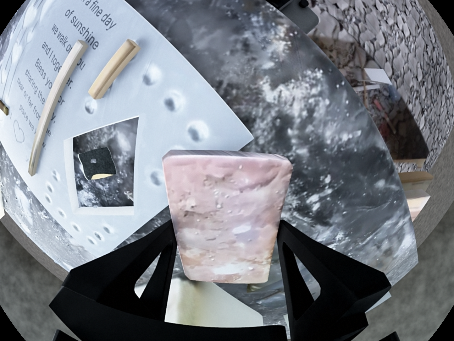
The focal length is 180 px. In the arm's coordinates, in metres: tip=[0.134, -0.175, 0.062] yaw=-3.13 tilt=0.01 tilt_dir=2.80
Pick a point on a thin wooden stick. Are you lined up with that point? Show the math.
Thin wooden stick: at (43, 124)
Going straight down, the gripper lands at: (227, 195)
Offset right in the image ≈ -0.161 m
Offset up in the image ≈ 0.076 m
Image right, in the arm's axes = (cos(yaw), sin(yaw)) = (cos(-3.13), sin(-3.13)) = (-1.000, -0.012)
Image up, in the arm's axes = (-sin(yaw), cos(yaw)) = (0.012, -1.000)
Move = offset right × image right + offset up × image up = -0.161 × (-1.000, -0.012) + 0.076 × (0.012, -1.000) = (0.162, -0.074) m
New position = tip + move = (0.134, -0.175) + (0.162, -0.074) = (0.296, -0.249) m
Distance to move = √(0.162² + (-0.074)²) = 0.178 m
Lined up (within 0.02 m)? 0.178 ≥ 0.02, so no
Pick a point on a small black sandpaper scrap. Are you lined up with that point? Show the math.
Small black sandpaper scrap: at (107, 168)
Going straight down, the gripper lands at: (227, 195)
Offset right in the image ≈ -0.105 m
Offset up in the image ≈ 0.025 m
Image right, in the arm's axes = (cos(yaw), sin(yaw)) = (cos(-3.13), sin(-3.13)) = (-1.000, -0.012)
Image up, in the arm's axes = (-sin(yaw), cos(yaw)) = (0.012, -1.000)
Move = offset right × image right + offset up × image up = -0.105 × (-1.000, -0.012) + 0.025 × (0.012, -1.000) = (0.105, -0.024) m
New position = tip + move = (0.134, -0.175) + (0.105, -0.024) = (0.239, -0.199) m
Distance to move = √(0.105² + (-0.024)²) = 0.108 m
Lined up (within 0.02 m)? 0.108 ≥ 0.02, so no
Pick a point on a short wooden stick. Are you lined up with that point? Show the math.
Short wooden stick: at (129, 44)
Going straight down, the gripper lands at: (227, 195)
Offset right in the image ≈ -0.060 m
Offset up in the image ≈ 0.116 m
Image right, in the arm's axes = (cos(yaw), sin(yaw)) = (cos(-3.13), sin(-3.13)) = (-1.000, -0.012)
Image up, in the arm's axes = (-sin(yaw), cos(yaw)) = (0.012, -1.000)
Move = offset right × image right + offset up × image up = -0.060 × (-1.000, -0.012) + 0.116 × (0.012, -1.000) = (0.061, -0.115) m
New position = tip + move = (0.134, -0.175) + (0.061, -0.115) = (0.195, -0.290) m
Distance to move = √(0.061² + (-0.115)²) = 0.130 m
Lined up (within 0.02 m)? 0.130 ≥ 0.02, so no
